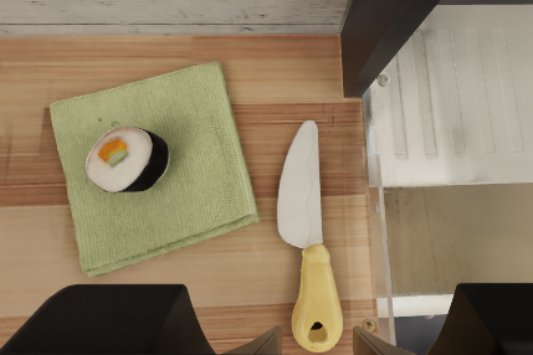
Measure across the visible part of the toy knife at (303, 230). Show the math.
Physical size ≈ 11.4 cm
Edges: (292, 141), (320, 352)
Apparent size = √((320 - 292)² + (352 - 141)²) = 213 px
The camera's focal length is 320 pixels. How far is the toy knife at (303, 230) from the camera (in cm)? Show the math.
Depth = focal length × physical size / apparent size = 320 × 11.4 / 213 = 17.1 cm
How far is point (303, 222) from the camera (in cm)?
18.8
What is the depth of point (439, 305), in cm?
26.3
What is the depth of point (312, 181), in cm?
19.4
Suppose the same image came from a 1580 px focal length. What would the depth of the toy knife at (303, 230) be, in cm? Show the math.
Depth = focal length × physical size / apparent size = 1580 × 11.4 / 213 = 84.6 cm
